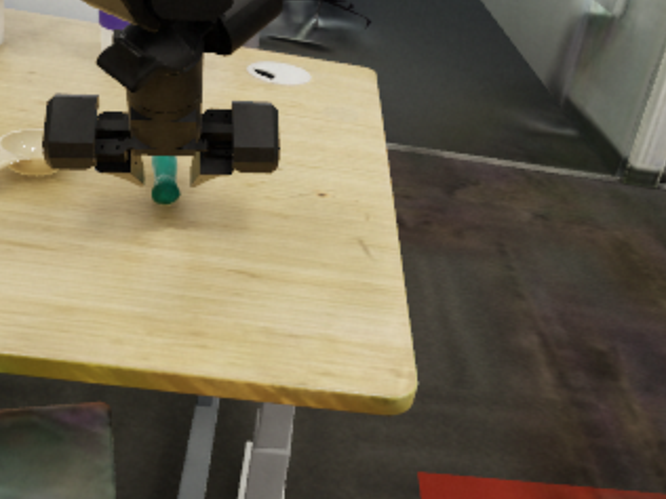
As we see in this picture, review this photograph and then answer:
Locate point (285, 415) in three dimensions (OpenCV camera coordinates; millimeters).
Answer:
(-59, 211, 1029)

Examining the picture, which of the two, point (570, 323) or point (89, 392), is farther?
point (570, 323)

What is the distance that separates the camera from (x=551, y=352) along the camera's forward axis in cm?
207.7

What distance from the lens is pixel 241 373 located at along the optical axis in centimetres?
56.2

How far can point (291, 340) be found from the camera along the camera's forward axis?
0.603 meters

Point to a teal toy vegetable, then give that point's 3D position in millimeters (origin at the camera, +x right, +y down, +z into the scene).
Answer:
[167,190], at (-151, -54, 733)

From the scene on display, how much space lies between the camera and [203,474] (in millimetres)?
1425

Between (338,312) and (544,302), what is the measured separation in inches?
69.21

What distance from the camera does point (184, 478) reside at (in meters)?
1.410

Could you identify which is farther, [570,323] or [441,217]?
[441,217]

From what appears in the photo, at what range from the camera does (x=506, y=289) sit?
2.316 metres

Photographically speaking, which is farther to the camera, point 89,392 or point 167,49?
point 89,392

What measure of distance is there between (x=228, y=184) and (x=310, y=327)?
24.1 cm

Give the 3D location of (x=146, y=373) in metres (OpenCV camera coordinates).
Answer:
(-0.126, 0.084, 0.553)

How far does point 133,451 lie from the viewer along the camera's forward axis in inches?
62.38

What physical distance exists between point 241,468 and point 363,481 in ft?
0.793

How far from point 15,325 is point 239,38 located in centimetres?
25.9

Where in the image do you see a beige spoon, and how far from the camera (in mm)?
(11, 150), 766 mm

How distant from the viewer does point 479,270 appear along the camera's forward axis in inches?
93.92
